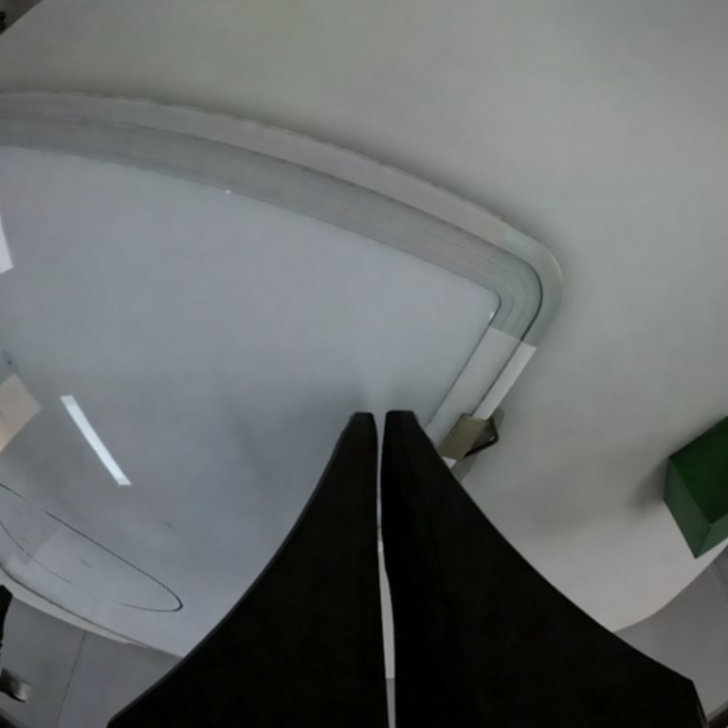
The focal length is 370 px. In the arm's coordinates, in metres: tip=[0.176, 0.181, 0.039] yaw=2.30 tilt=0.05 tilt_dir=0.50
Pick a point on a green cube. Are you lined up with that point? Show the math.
Green cube: at (709, 502)
Spot straight below the gripper: (376, 380)
Error right in the image ≈ 0.166 m
Error up in the image ≈ -0.059 m
Image right, in the arm's axes = (cos(yaw), sin(yaw)) = (cos(2.30), sin(2.30)) = (-0.666, 0.746)
Image up, in the arm's axes = (-sin(yaw), cos(yaw)) = (-0.746, -0.666)
Move = error right * image right + error up * image up = 0.166 * (-0.666, 0.746) + (-0.059) * (-0.746, -0.666) = (-0.067, 0.163) m
Goal = tip + move = (0.176, 0.181) + (-0.067, 0.163) = (0.109, 0.344) m
Length of the move = sqrt((-0.067)^2 + 0.163^2) = 0.176 m
Lined up (within 0.02 m)? 0.176 >= 0.02, so no
